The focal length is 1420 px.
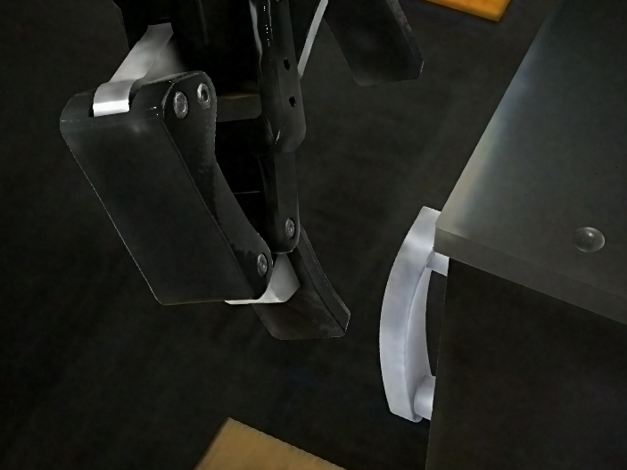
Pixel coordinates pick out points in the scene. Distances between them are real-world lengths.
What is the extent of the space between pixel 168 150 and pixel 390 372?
0.173 meters

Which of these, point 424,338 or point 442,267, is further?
point 424,338

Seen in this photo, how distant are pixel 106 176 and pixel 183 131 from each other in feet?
0.072

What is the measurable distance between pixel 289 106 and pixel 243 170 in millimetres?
21

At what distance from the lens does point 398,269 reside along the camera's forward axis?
407mm

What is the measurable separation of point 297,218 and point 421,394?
135mm

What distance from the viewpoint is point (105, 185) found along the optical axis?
1.017 ft

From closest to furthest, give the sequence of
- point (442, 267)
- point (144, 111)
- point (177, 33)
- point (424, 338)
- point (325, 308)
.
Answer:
point (144, 111)
point (177, 33)
point (325, 308)
point (442, 267)
point (424, 338)

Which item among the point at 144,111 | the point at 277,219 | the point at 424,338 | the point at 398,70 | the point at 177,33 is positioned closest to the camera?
the point at 144,111

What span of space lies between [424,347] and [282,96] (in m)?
0.150

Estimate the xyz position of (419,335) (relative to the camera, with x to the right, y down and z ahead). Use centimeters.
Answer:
(3.4, 3.2, 44.8)

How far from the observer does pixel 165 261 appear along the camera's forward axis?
32.2cm

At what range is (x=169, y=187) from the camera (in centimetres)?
30.5

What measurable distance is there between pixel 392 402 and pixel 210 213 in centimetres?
17.3

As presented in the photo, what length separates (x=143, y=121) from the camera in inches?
11.57

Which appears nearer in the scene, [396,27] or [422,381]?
[396,27]

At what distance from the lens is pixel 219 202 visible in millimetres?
310

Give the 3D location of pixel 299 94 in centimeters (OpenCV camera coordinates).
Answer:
(-0.3, -3.4, 33.9)

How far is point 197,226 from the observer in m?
0.311

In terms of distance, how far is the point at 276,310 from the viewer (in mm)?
368

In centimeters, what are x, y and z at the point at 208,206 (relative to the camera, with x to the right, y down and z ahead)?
(-2.3, -0.6, 30.6)

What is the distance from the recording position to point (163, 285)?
328mm
